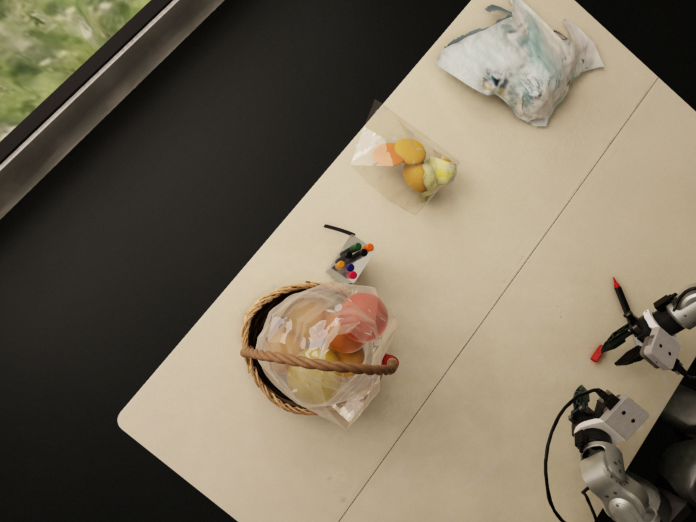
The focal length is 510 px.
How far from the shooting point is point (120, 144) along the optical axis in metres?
1.660

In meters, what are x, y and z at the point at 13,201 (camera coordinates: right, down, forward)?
(-1.028, -0.184, 1.565)

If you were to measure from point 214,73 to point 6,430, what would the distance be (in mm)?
1293

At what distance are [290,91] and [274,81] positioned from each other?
0.213 ft

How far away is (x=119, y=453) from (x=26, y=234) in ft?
2.422

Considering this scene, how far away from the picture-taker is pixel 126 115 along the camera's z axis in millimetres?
1672

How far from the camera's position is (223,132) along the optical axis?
1.720m

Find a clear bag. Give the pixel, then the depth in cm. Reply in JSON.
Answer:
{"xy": [395, 150], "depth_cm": 89.8}

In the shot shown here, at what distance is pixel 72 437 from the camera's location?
61.01 inches

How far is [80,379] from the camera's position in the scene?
61.79 inches

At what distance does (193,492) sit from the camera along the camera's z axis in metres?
1.591

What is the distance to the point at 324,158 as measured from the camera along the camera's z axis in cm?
176.9

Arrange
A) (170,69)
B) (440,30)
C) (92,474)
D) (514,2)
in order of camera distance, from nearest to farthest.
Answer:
(514,2) < (92,474) < (170,69) < (440,30)

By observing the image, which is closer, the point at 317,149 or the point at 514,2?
the point at 514,2

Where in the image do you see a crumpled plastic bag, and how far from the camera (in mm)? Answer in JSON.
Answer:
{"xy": [513, 47], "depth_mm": 971}

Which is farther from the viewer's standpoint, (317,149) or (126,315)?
(317,149)

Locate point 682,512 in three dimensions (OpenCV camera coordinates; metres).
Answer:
(0.689, 0.518, 1.055)

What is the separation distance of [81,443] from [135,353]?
0.304 meters

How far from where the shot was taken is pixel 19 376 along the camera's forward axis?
154.2cm
